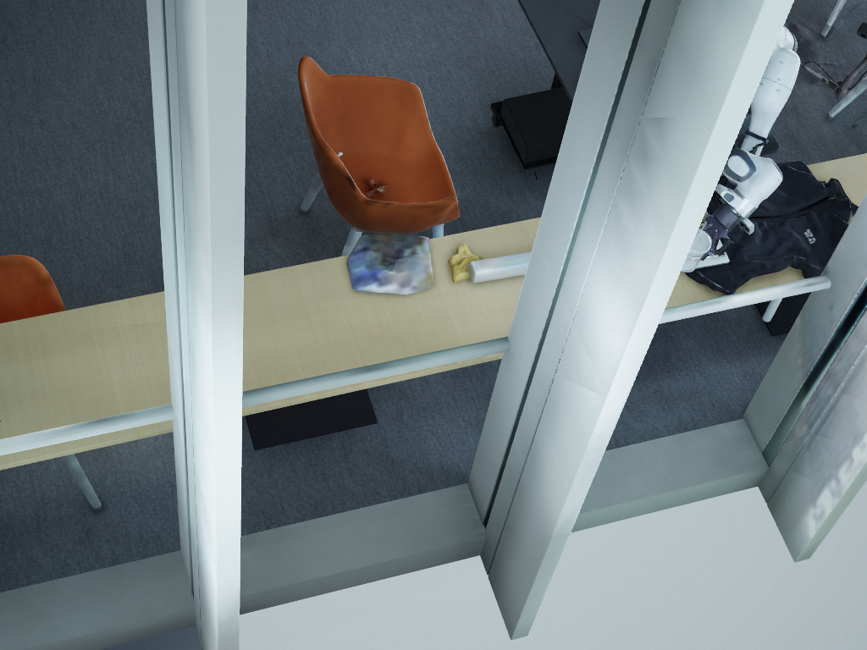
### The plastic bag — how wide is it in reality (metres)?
0.26

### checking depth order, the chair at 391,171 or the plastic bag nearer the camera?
plastic bag

